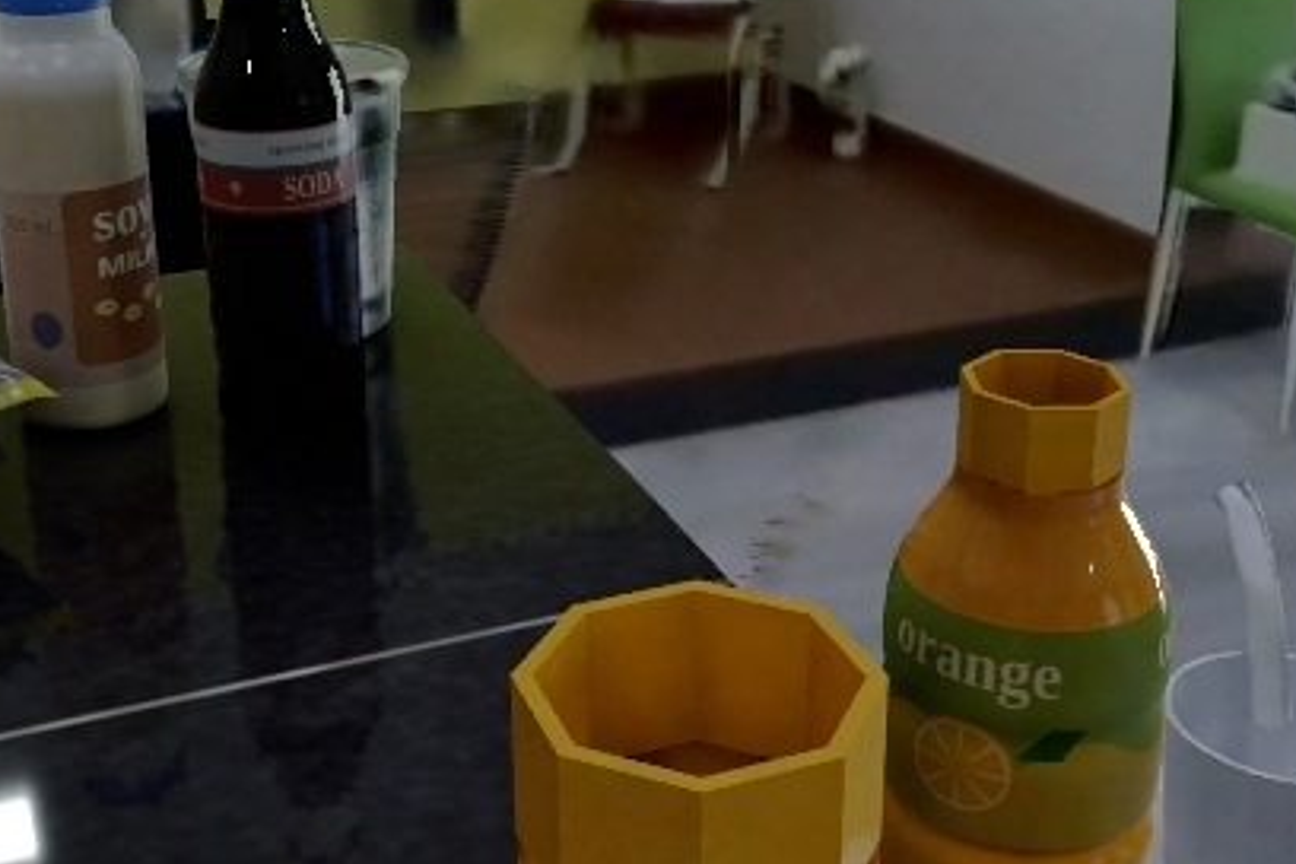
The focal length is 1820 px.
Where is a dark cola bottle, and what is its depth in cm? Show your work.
Location: (274, 376)
Edge pixels: (197, 180), (355, 173)
Span in pixels = sqrt((355 - 197)^2 + (180 - 173)^2) = 158 px
Real span: about 5.5 cm
Distance = focal length * real span / span in pixels = 1820 * 5.5 / 158 = 63.4 cm
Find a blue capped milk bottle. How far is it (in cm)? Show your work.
Location: (81, 312)
Edge pixels: (53, 16), (91, 428)
Span in pixels = sqrt((91 - 53)^2 + (428 - 16)^2) = 414 px
Real span: about 14.9 cm
Distance = focal length * real span / span in pixels = 1820 * 14.9 / 414 = 65.5 cm
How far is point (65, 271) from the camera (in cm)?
63.9
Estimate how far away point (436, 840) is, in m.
0.438
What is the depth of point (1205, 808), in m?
1.036
